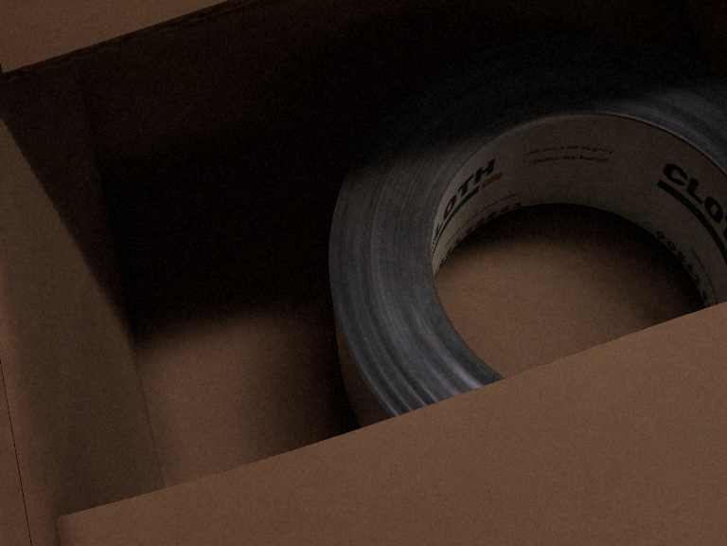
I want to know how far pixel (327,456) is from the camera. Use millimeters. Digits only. 176
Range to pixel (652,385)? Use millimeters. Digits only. 178
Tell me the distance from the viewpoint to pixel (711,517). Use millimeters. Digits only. 168
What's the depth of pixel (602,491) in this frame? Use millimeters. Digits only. 170
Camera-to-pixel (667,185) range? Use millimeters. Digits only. 301
